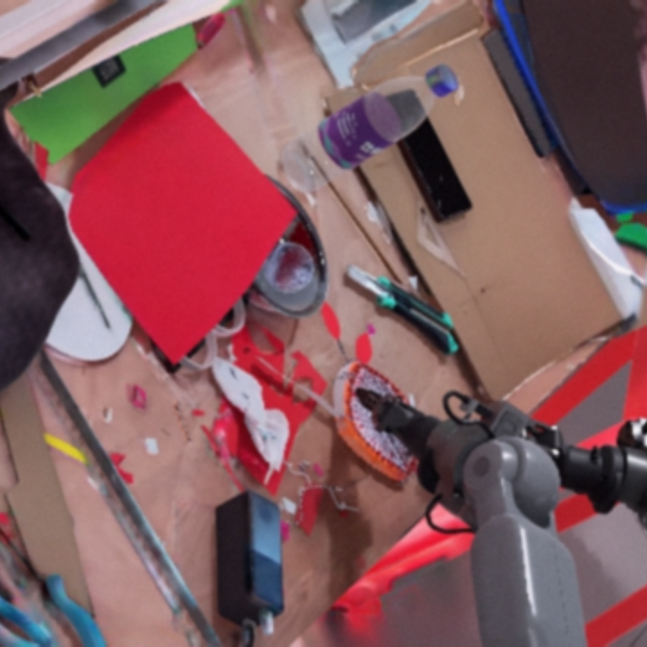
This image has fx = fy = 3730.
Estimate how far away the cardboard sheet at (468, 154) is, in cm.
446.5
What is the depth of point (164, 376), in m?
3.806
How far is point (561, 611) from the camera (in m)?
3.661
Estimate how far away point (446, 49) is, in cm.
451.1
